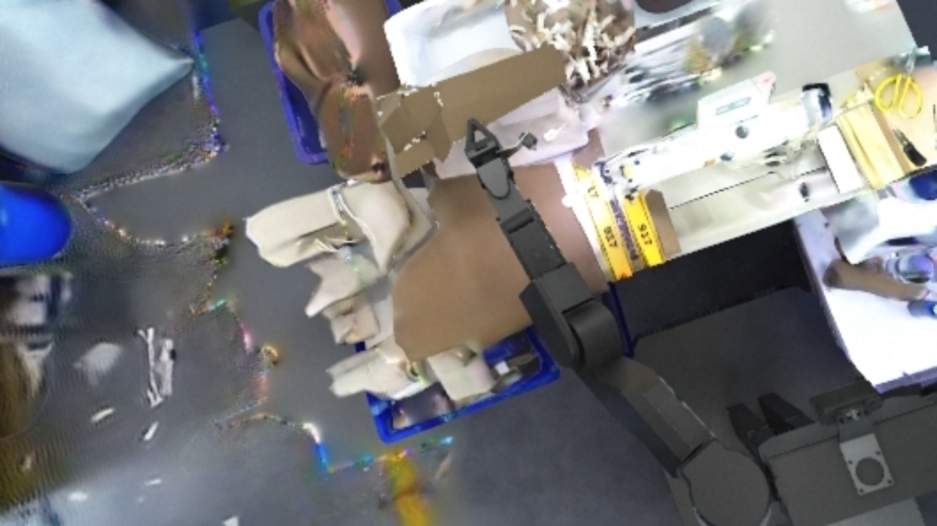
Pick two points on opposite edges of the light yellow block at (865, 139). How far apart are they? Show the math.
Actual size ≈ 18.1 cm
Edges: (851, 111), (887, 183)
Apparent size = sqrt((887 - 851)^2 + (183 - 111)^2) = 80 px
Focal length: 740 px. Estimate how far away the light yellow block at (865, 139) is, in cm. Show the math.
Depth = focal length * actual size / apparent size = 740 * 18.1 / 80 = 167.4 cm
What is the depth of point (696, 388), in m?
2.151
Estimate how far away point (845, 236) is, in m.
1.809
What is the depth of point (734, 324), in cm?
216.4
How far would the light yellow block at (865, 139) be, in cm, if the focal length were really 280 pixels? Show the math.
Depth = focal length * actual size / apparent size = 280 * 18.1 / 80 = 63.4 cm
